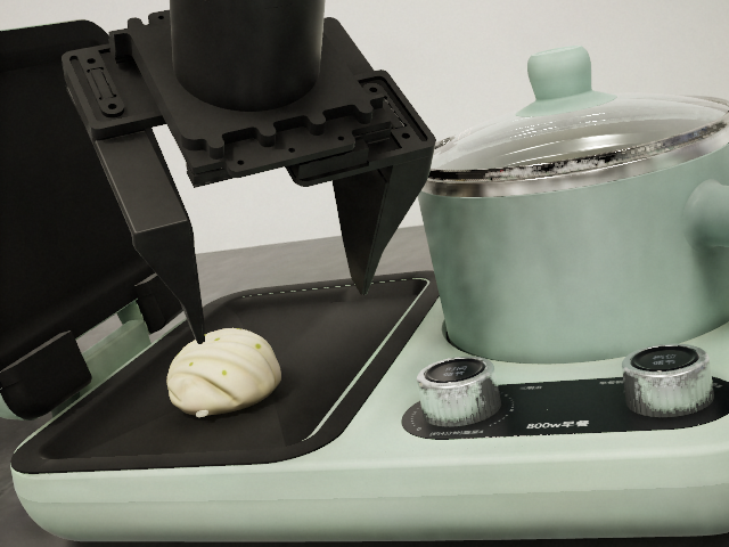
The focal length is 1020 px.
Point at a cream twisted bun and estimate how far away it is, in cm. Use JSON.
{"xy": [234, 383], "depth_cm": 49.1}
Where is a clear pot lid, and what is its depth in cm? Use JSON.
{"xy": [582, 132], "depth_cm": 45.2}
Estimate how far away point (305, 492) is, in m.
0.414
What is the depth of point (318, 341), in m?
0.584
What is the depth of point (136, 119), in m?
0.396
